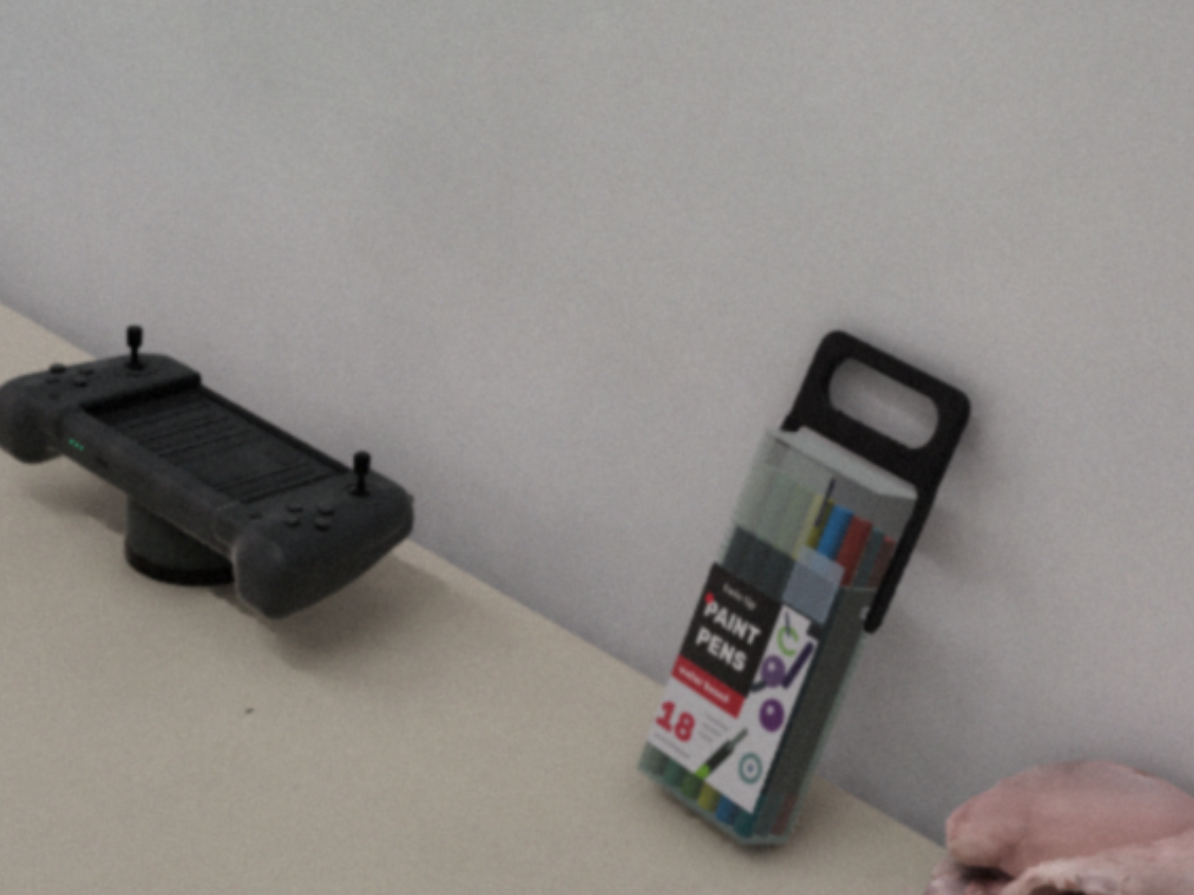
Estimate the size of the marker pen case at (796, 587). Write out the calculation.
Real span ≈ 19.5 cm
Endpoints: (699, 814), (895, 357)
Span in pixels = √((895 - 699)² + (814 - 357)²) = 497 px
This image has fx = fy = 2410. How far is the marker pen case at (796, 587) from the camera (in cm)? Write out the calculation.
Depth = focal length × real span / span in pixels = 2410 × 19.5 / 497 = 94.6 cm
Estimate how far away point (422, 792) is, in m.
0.957
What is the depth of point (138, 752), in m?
0.956
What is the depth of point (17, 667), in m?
1.000
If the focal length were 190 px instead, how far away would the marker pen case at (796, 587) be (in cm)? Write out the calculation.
Depth = focal length × real span / span in pixels = 190 × 19.5 / 497 = 7.5 cm
